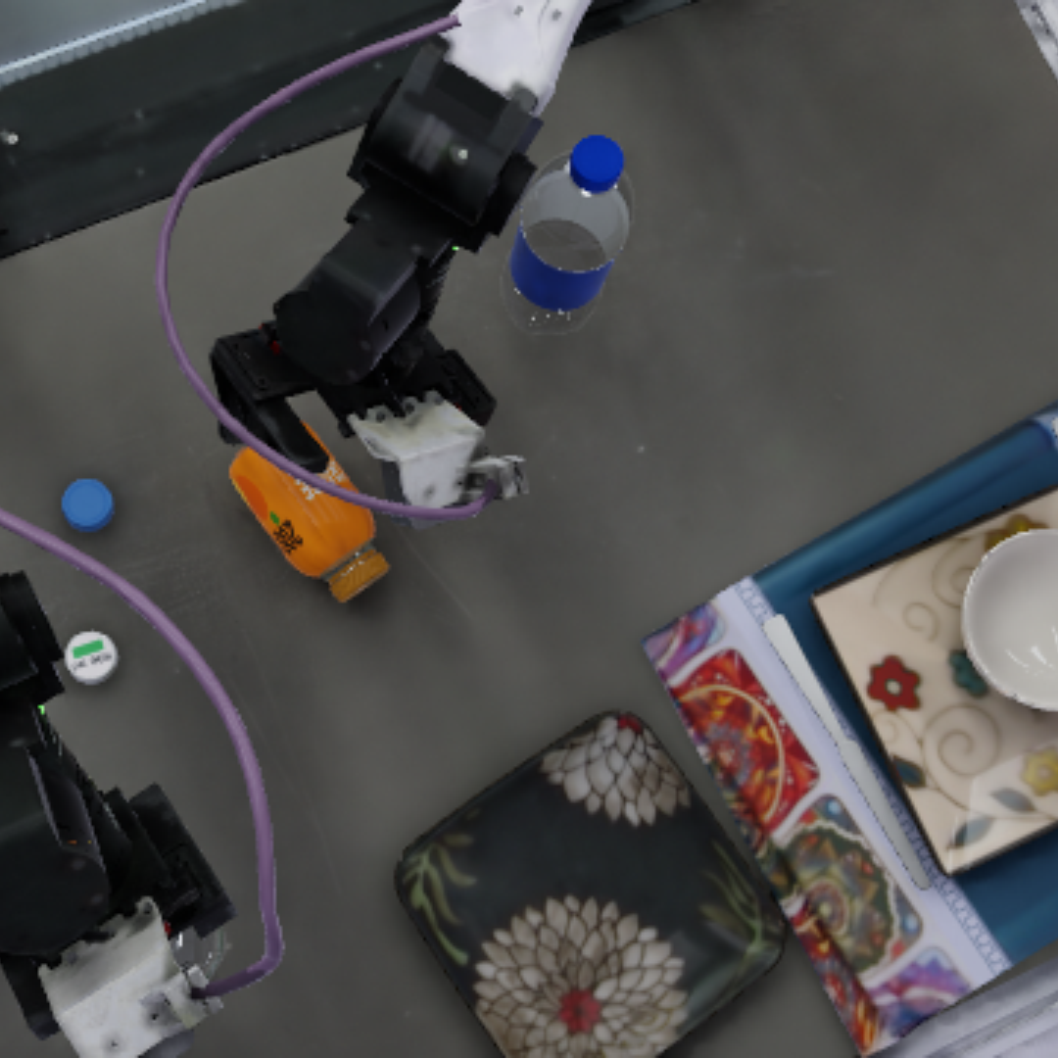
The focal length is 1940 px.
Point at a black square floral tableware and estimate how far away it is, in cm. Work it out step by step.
Pixel: (639, 880)
Endpoints: (498, 778), (681, 1040)
Span in pixels = sqrt((681 - 498)**2 + (1040 - 778)**2) = 320 px
True span ~ 19.7 cm
Depth = focal length * true span / span in pixels = 1940 * 19.7 / 320 = 119.4 cm
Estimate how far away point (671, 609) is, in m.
1.288
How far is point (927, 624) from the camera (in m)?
1.294
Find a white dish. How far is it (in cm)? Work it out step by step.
Pixel: (1044, 648)
Endpoints: (1052, 529), (1052, 710)
Span in pixels = 710 - 529 = 181 px
True span ~ 11.7 cm
Depth = focal length * true span / span in pixels = 1940 * 11.7 / 181 = 125.4 cm
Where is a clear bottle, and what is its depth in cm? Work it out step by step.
Pixel: (583, 239)
Endpoints: (517, 229), (611, 265)
Span in pixels = sqrt((611 - 517)**2 + (265 - 229)**2) = 101 px
True span ~ 6.3 cm
Depth = focal length * true span / span in pixels = 1940 * 6.3 / 101 = 121.0 cm
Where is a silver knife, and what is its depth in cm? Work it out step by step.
Pixel: (815, 697)
Endpoints: (770, 618), (931, 887)
Span in pixels = sqrt((931 - 770)**2 + (887 - 618)**2) = 313 px
True span ~ 20.2 cm
Depth = focal length * true span / span in pixels = 1940 * 20.2 / 313 = 125.2 cm
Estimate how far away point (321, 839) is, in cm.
123.1
